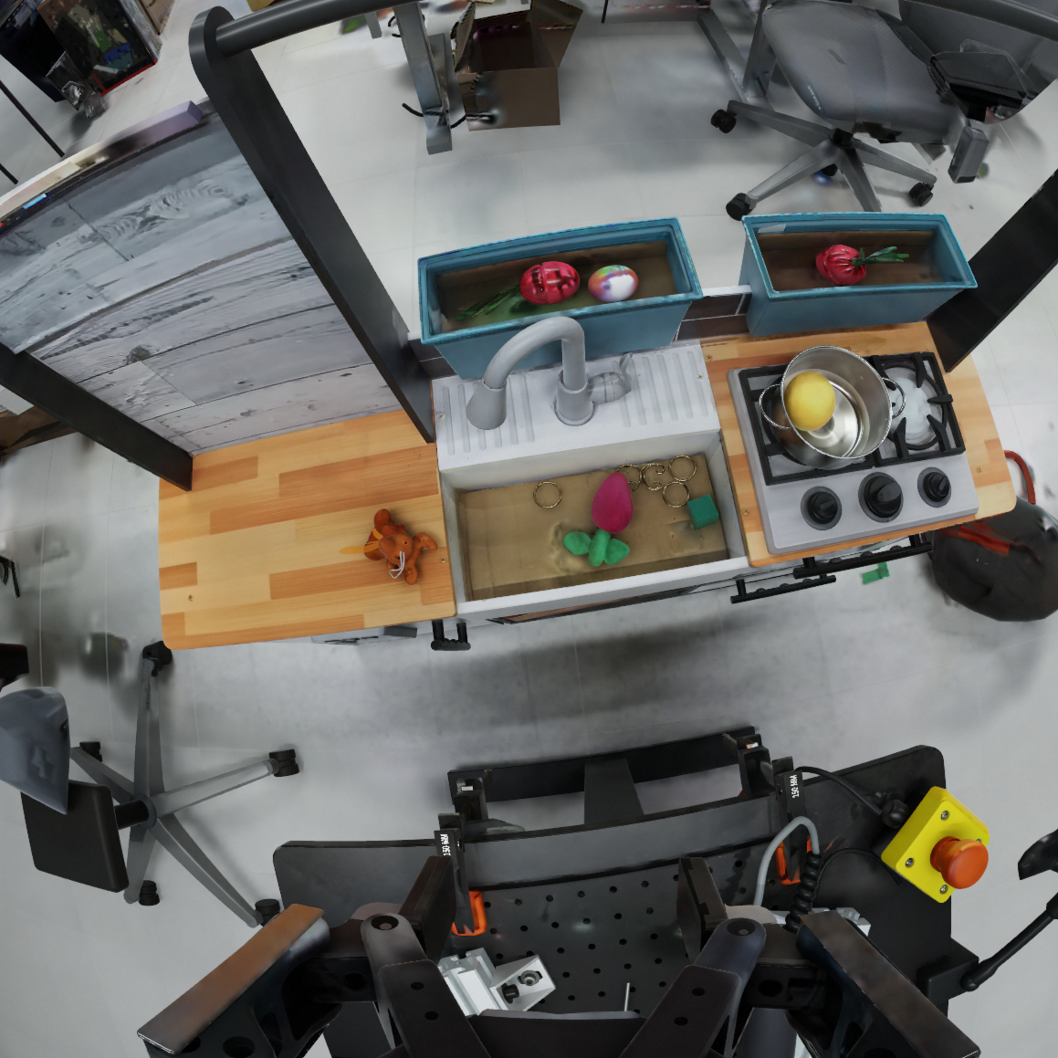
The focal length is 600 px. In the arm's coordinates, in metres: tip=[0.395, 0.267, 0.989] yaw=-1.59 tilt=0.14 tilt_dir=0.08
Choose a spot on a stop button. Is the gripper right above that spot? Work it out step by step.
Stop button: at (948, 857)
Spot straight below the gripper: (585, 684)
Offset right in the image ≈ 0.276 m
Offset up in the image ≈ -0.104 m
Image right, in the arm's axes = (cos(yaw), sin(yaw)) = (cos(-1.59), sin(-1.59)) = (-0.019, -1.000)
Image up, in the arm's axes = (-sin(yaw), cos(yaw)) = (1.000, -0.019)
Move = offset right × image right + offset up × image up = 0.276 × (-0.019, -1.000) + (-0.104) × (1.000, -0.019) = (-0.109, -0.274) m
Target = tip + move = (0.395, 0.267) + (-0.109, -0.274) = (0.286, -0.007) m
Length of the move = √((-0.109)² + (-0.274)²) = 0.295 m
Lined up (within 0.02 m)? 0.295 ≥ 0.02, so no
